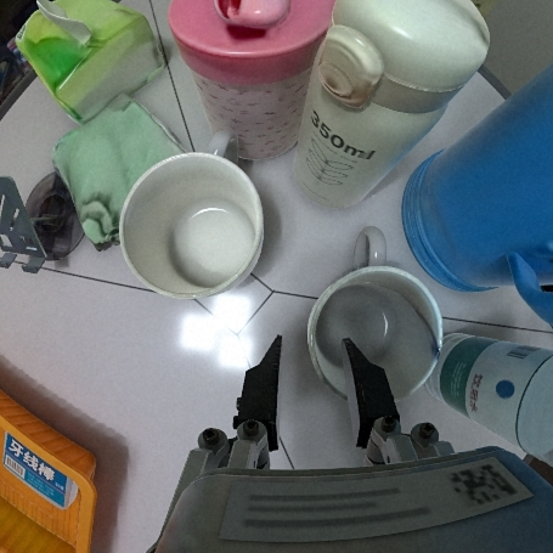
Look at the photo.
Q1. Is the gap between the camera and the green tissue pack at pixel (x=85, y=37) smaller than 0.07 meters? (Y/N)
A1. N

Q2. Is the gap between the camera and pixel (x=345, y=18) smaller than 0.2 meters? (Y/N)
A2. Y

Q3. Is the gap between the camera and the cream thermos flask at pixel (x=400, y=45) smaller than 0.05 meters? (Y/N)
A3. N

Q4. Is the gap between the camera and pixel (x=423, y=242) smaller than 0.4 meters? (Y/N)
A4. Y

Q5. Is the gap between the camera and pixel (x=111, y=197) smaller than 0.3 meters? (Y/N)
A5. Y

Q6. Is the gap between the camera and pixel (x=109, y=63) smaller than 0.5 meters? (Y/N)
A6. Y

